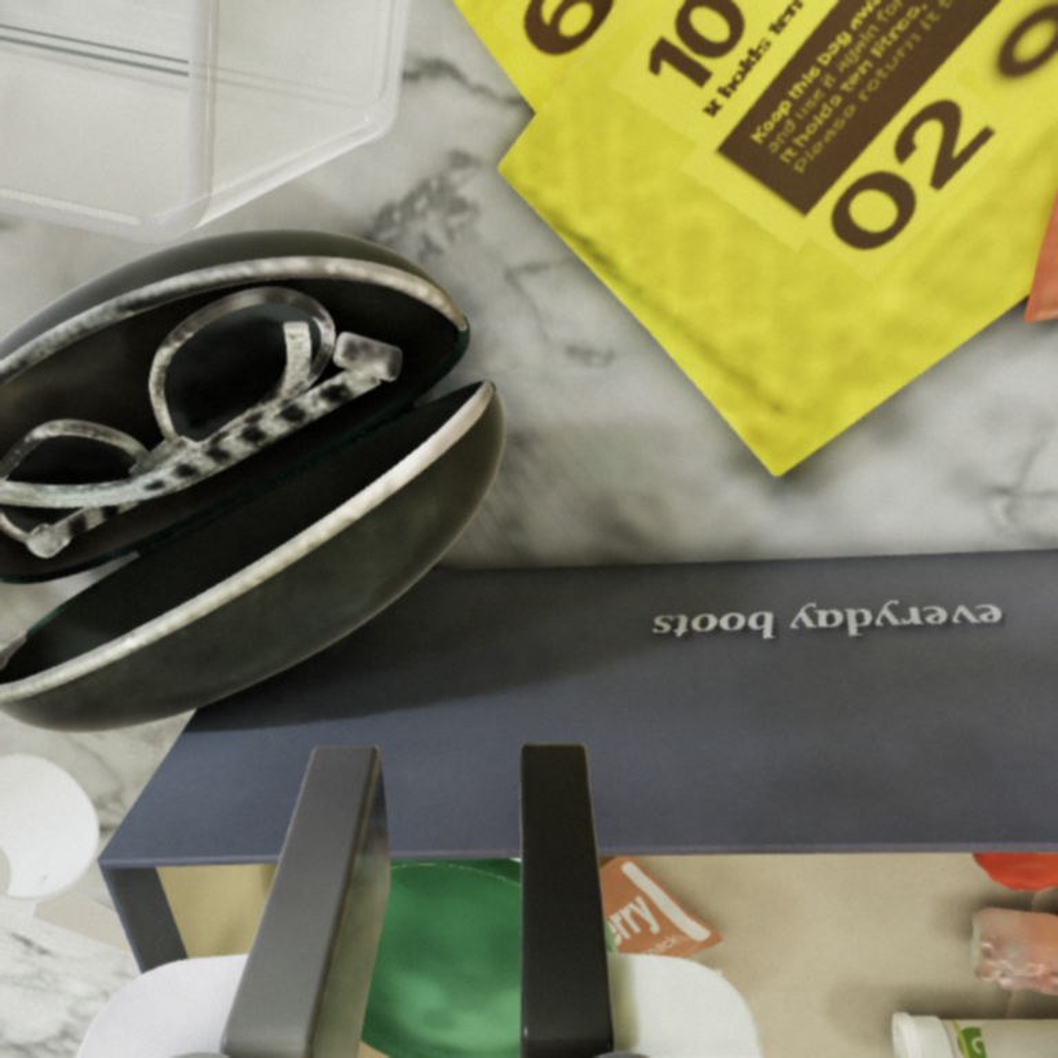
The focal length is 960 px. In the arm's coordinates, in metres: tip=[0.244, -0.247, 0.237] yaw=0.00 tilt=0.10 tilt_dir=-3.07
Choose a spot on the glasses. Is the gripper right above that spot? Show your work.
Glasses: pixel (98, 474)
Where the gripper would land: (560, 372)
Gap right in the image: about -0.125 m
Gap up in the image: about -0.026 m
Image right, in the arm's axes = (cos(yaw), sin(yaw)) = (cos(0.00), sin(0.00)) = (1.000, 0.000)
Image up, in the arm's axes = (-sin(yaw), cos(yaw)) = (0.000, 1.000)
Move = gap right * image right + gap up * image up = -0.125 * (1.000, 0.000) + (-0.026) * (0.000, 1.000) = (-0.125, -0.026) m
New position = tip + move = (0.244, -0.247) + (-0.125, -0.026) = (0.119, -0.273) m
Length of the move = sqrt((-0.125)^2 + (-0.026)^2) = 0.128 m
Lined up (within 0.02 m)? 0.128 >= 0.02, so no
